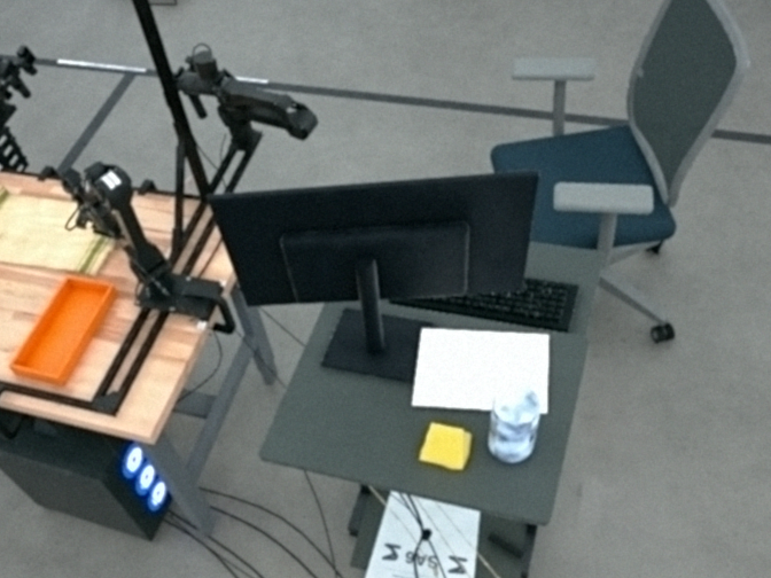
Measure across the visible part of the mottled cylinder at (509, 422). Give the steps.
True span: about 8.6 cm
Edges: (491, 421), (536, 425)
Apparent span = sqrt((536 - 491)^2 + (425 - 421)^2) = 45 px
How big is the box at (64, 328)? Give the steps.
True span: about 32.0 cm
Edges: (34, 379), (93, 281)
Apparent span = sqrt((93 - 34)^2 + (379 - 281)^2) = 114 px
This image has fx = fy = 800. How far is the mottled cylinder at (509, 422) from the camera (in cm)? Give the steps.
Distance = focal length * true span / apparent span = 800 * 8.6 / 45 = 152.9 cm
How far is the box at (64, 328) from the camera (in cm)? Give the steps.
Distance = focal length * true span / apparent span = 800 * 32.0 / 114 = 224.6 cm
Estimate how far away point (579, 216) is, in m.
2.501
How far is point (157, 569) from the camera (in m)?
2.636
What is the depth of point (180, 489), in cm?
237.4
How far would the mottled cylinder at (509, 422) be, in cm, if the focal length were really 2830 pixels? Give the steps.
Distance = focal length * true span / apparent span = 2830 * 8.6 / 45 = 540.8 cm
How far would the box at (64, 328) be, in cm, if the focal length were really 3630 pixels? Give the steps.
Distance = focal length * true span / apparent span = 3630 * 32.0 / 114 = 1018.9 cm
